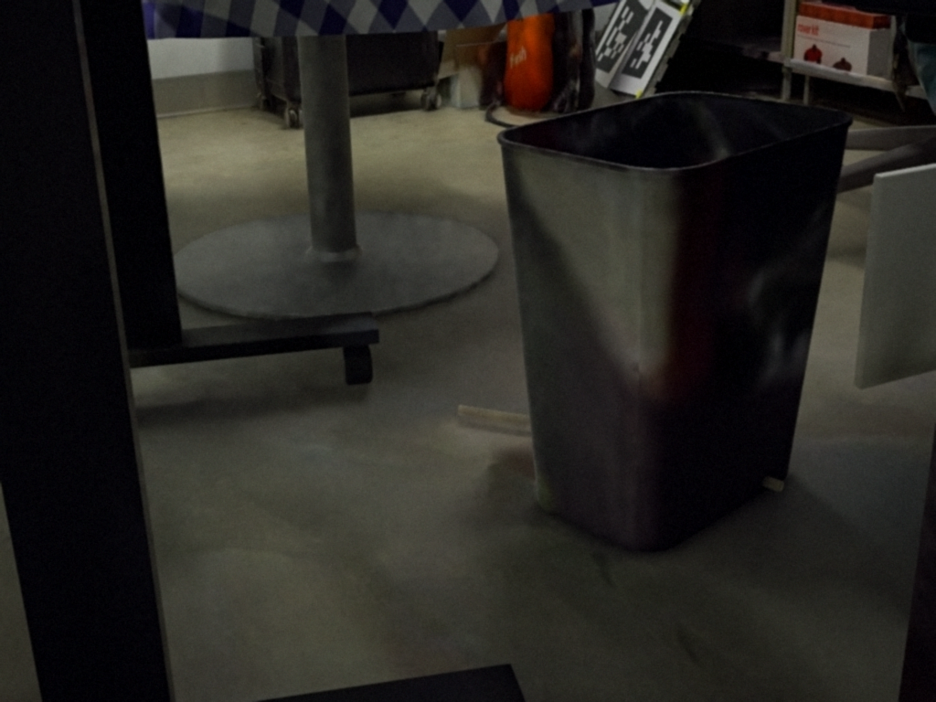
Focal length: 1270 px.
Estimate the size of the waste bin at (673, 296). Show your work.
Actual size ≈ 48.1 cm
Edge pixels: (671, 92), (719, 519)
Apparent size = √((719 − 671)² + (519 − 92)²) = 430 px
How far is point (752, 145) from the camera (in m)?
1.402
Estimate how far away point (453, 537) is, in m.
1.336
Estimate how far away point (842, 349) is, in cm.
176.6
